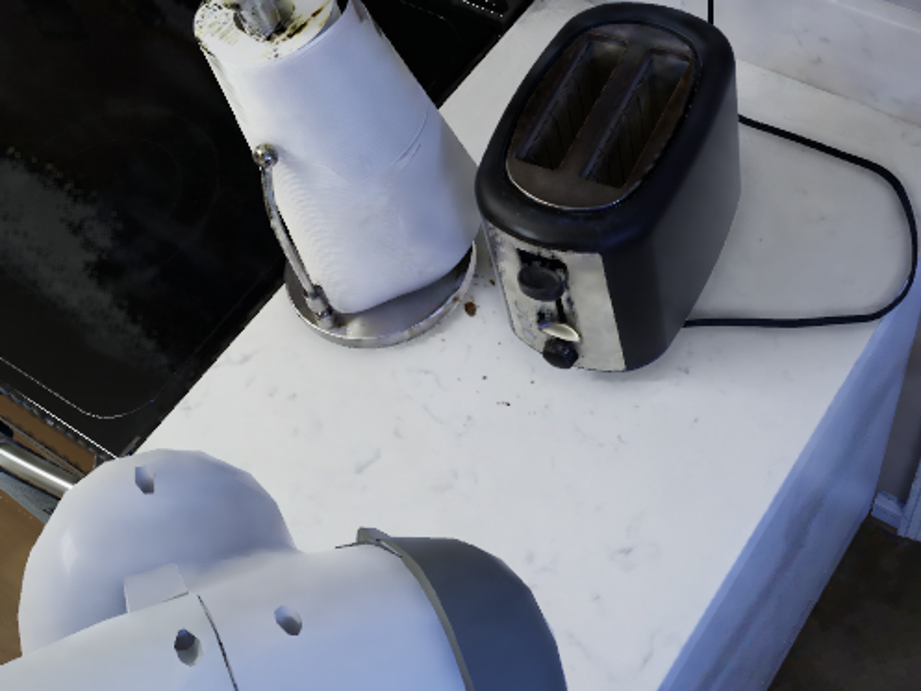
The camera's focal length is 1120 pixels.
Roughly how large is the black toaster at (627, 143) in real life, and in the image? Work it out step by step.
Actual size ~ 29.0 cm
Endpoints: (538, 351), (684, 11)
Size in pixels = sqrt((684 - 538)**2 + (351 - 11)**2) = 370 px
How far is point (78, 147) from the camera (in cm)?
114.6
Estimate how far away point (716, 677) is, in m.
1.191
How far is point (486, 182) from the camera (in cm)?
80.9
